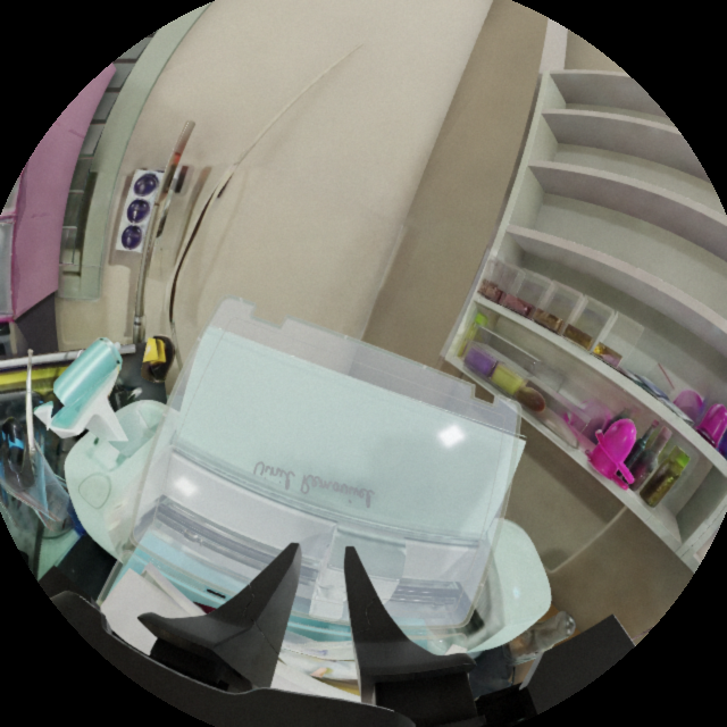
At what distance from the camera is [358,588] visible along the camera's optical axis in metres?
0.07

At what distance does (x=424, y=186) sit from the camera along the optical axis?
507 mm

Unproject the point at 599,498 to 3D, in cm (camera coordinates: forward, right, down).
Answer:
(28.3, 38.5, 22.0)

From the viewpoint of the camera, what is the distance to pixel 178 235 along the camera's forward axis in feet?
1.15

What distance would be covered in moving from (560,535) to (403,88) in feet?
3.10

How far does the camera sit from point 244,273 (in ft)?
1.47

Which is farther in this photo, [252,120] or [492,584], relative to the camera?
[252,120]

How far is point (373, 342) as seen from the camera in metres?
0.63

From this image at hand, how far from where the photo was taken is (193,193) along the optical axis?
32.7cm

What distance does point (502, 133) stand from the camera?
0.34 meters

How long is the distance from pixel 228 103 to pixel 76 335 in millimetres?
501

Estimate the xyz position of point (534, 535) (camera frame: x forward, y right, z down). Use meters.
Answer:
(0.362, 0.319, 0.322)

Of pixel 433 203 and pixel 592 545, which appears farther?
pixel 433 203

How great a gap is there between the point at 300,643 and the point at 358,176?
2.253 feet

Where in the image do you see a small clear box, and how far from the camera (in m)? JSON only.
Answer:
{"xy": [616, 347], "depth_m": 0.238}

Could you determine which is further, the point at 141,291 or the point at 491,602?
the point at 141,291

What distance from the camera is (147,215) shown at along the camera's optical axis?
0.27 m

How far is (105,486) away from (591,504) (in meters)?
0.63
